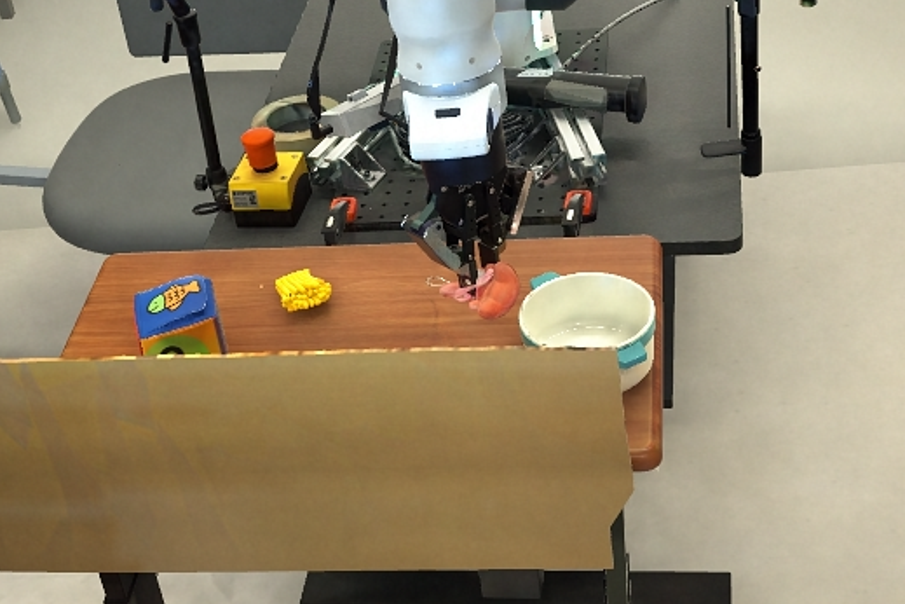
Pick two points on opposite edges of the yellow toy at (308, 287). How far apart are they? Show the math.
Real size: about 4.4 cm
Opposite edges: (282, 296), (324, 282)
Size in pixels = sqrt((324 - 282)^2 + (296 - 282)^2) = 44 px
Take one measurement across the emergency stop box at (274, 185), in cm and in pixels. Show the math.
Real size: about 9.3 cm
Opposite edges: (235, 172), (310, 197)
Size in pixels = sqrt((310 - 235)^2 + (197 - 172)^2) = 79 px
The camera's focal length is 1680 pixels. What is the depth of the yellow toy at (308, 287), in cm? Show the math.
Depth = focal length * real size / size in pixels = 1680 * 4.4 / 44 = 168.0 cm
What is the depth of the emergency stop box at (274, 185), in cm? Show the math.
Depth = focal length * real size / size in pixels = 1680 * 9.3 / 79 = 197.8 cm
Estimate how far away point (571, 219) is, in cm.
177.8
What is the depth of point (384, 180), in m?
1.96
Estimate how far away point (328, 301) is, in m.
1.72
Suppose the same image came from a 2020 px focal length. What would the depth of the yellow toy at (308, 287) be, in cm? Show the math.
Depth = focal length * real size / size in pixels = 2020 * 4.4 / 44 = 202.0 cm
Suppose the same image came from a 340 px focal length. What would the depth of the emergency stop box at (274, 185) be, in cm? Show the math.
Depth = focal length * real size / size in pixels = 340 * 9.3 / 79 = 40.0 cm
